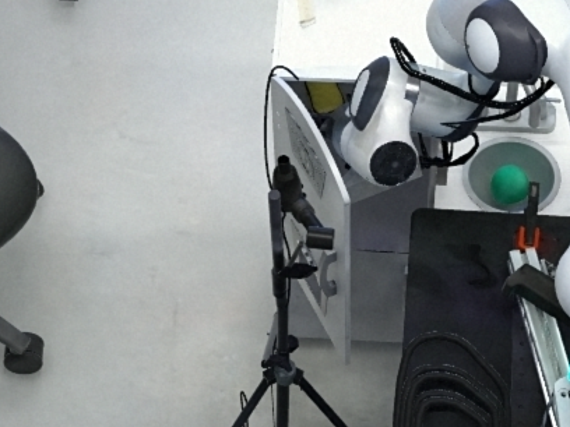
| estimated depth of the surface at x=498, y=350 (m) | 2.7 |
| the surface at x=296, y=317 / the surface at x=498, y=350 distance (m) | 0.8 |
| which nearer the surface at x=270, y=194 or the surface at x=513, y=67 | surface at x=513, y=67 |
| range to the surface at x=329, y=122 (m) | 2.9 |
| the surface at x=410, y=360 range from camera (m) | 2.7 |
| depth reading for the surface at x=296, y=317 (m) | 3.4 |
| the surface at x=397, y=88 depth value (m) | 2.7 |
